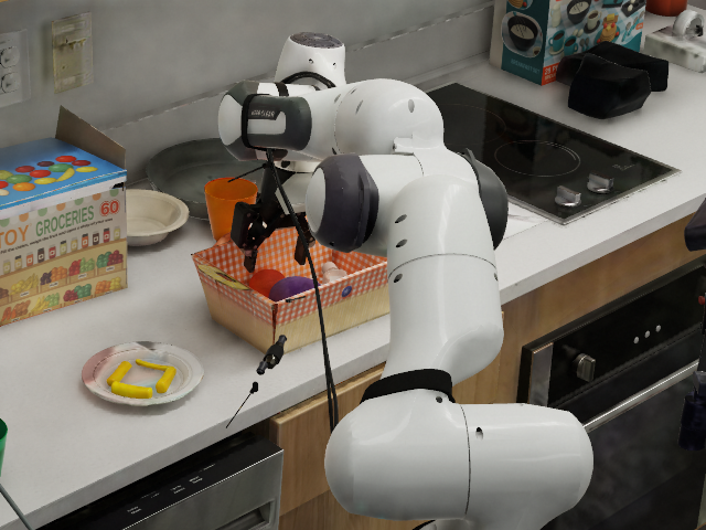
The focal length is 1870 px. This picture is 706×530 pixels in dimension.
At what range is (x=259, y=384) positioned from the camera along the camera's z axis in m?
2.43

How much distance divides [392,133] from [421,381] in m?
0.35

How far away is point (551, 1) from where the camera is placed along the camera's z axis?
10.909 feet

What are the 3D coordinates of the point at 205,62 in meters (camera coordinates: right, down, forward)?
(-0.237, -0.326, 3.008)

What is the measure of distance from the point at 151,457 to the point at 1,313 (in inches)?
14.80

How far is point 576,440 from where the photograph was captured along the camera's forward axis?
5.782ft

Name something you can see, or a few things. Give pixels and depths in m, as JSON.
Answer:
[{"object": "black pouch", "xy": [629, 72], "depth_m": 3.284}]

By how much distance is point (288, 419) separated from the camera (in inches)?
95.80

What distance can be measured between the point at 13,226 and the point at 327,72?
1.574 feet

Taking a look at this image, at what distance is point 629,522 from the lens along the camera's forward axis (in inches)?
127.39

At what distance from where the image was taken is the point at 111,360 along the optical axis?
2.45m

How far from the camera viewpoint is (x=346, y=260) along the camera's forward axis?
8.777 feet

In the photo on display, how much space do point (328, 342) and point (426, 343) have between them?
0.76 m

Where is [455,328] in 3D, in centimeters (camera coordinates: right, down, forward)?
(9.8, 6.1, 179.0)

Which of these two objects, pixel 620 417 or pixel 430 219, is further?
pixel 620 417

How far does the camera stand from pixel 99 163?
2.58 m

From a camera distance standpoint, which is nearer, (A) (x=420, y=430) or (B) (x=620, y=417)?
(A) (x=420, y=430)

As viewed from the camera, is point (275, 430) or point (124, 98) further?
point (124, 98)
